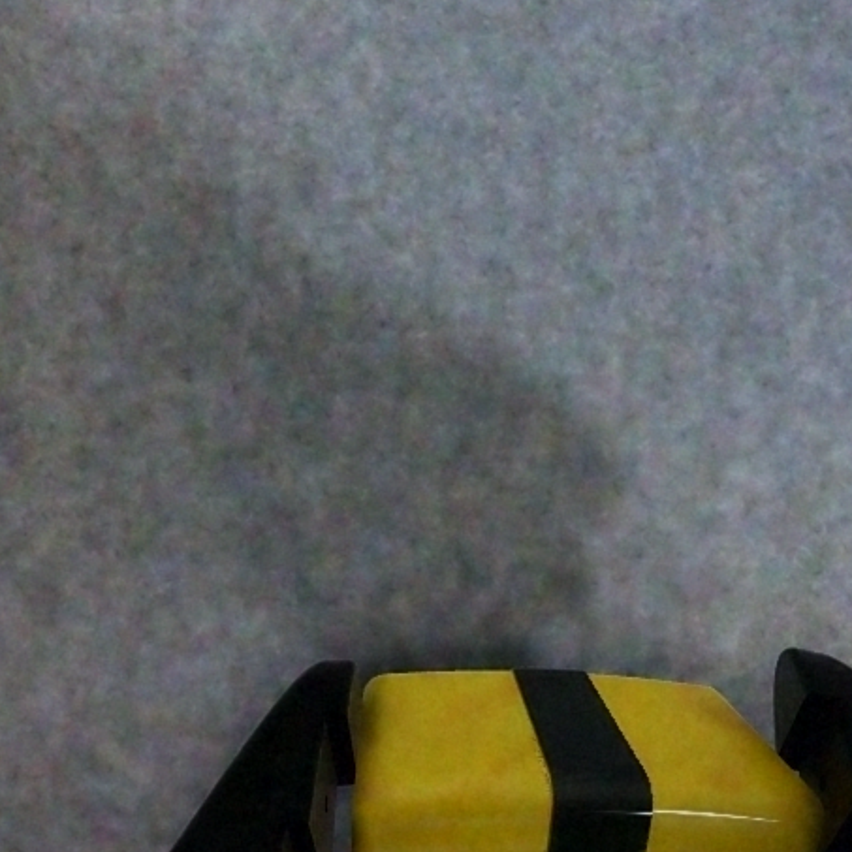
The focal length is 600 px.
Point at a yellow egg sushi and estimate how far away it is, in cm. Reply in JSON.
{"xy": [493, 785], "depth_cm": 5.1}
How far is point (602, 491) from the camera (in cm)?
8.6
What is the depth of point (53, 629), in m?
0.086
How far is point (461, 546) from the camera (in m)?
0.086
